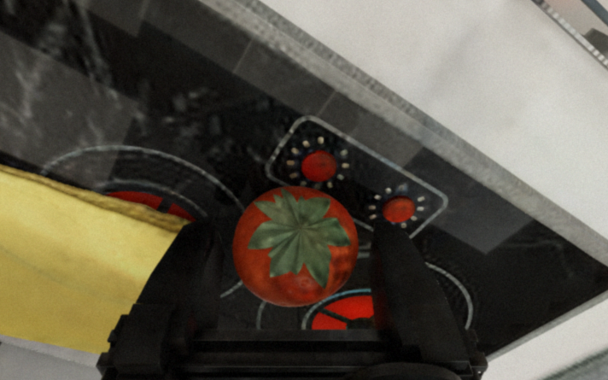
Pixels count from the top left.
Nearer to camera: the surface at (162, 96), or the surface at (232, 198)?
(1) the surface at (162, 96)
(2) the surface at (232, 198)
1
How far does the surface at (424, 277) sit from the surface at (316, 248)?
(1) 3.2 centimetres
(2) 6.0 centimetres
1
How far is the surface at (549, 90) located from the surface at (219, 167)?
(1) 6.2 centimetres
(2) 11.1 centimetres
(3) 19.7 centimetres
(4) 35.2 centimetres
2
